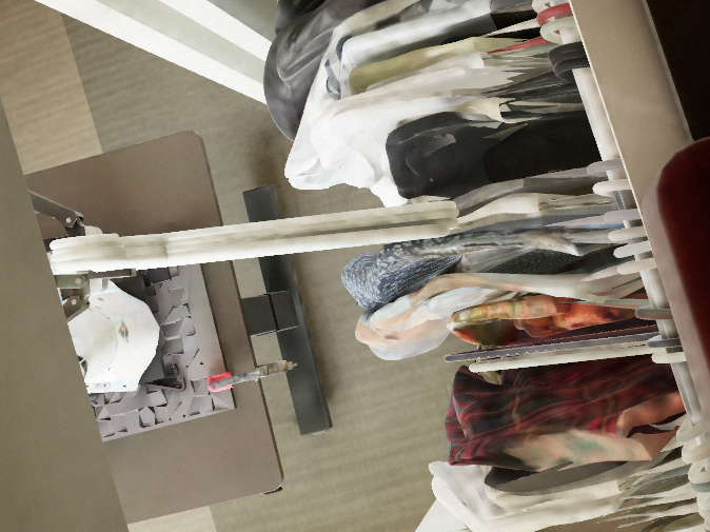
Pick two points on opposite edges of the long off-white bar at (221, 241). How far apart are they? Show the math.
True size ≈ 30.7 cm
Opposite edges: (53, 256), (459, 222)
Size in pixels = √((459 - 53)² + (256 - 222)²) = 407 px
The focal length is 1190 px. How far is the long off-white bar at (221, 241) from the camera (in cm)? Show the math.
Depth = focal length × true size / size in pixels = 1190 × 30.7 / 407 = 89.8 cm
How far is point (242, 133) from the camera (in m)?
2.742
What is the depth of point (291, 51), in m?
1.203
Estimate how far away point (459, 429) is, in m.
1.251
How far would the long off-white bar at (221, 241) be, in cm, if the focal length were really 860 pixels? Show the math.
Depth = focal length × true size / size in pixels = 860 × 30.7 / 407 = 64.9 cm
